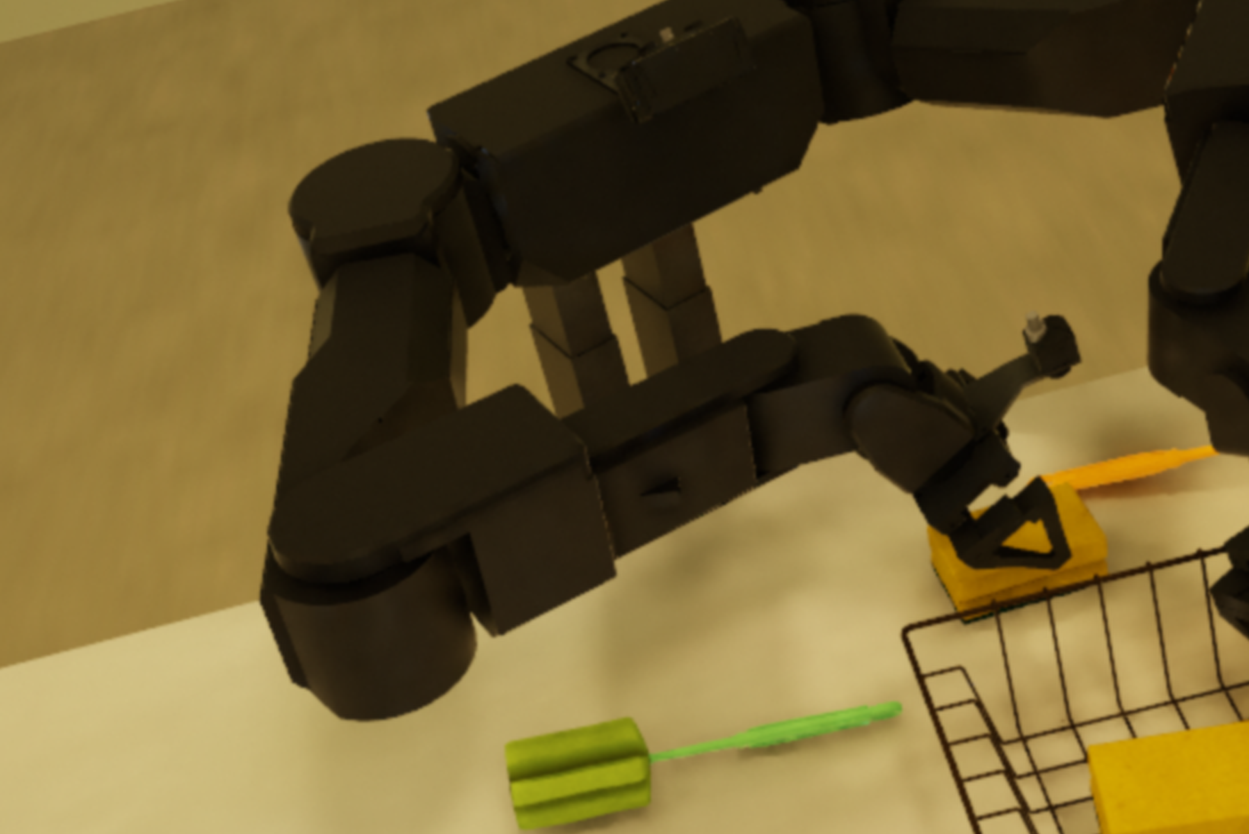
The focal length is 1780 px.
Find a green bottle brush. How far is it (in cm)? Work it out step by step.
Pixel: (590, 762)
Opposite edges: (509, 788), (901, 706)
Apparent span = sqrt((901 - 509)**2 + (788 - 706)**2) = 400 px
Actual span ~ 24.6 cm
Distance from the camera = focal length * actual span / apparent span = 1780 * 24.6 / 400 = 109.5 cm
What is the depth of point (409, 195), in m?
1.180
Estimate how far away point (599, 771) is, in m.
1.067
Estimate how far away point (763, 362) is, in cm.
101.3
